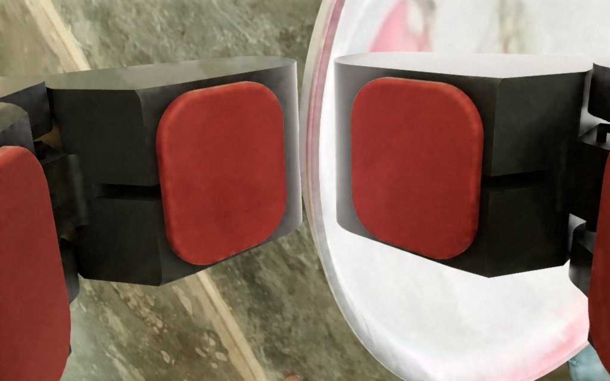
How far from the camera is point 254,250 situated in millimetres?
1362

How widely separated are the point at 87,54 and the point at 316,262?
29.09 inches

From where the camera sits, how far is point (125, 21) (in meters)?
1.317

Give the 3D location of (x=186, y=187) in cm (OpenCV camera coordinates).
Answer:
(-2.2, -0.1, 11.3)

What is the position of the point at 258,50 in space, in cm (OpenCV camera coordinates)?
(-8.6, -25.8, 112.7)

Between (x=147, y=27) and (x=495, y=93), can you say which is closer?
(x=495, y=93)

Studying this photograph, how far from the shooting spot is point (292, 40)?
1.072m

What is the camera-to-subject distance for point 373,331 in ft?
0.475

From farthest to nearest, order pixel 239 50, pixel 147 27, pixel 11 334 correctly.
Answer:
pixel 147 27 → pixel 239 50 → pixel 11 334

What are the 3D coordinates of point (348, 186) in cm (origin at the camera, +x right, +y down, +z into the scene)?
(1.0, -0.1, 13.6)

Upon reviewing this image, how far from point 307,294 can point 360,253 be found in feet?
3.831

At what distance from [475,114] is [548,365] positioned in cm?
11.1

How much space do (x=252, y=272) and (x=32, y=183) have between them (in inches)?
52.51

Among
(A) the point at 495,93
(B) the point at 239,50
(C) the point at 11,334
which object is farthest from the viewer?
(B) the point at 239,50

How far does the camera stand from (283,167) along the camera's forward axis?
130 millimetres

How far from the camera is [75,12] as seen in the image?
1410 millimetres

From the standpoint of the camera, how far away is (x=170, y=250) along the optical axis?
11.6 cm

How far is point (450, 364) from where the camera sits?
0.555 feet

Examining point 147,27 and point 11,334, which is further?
point 147,27

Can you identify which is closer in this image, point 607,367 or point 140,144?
point 607,367

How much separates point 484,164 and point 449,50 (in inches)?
3.69

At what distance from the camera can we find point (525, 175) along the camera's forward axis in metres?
0.115

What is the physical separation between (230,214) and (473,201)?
0.047 meters
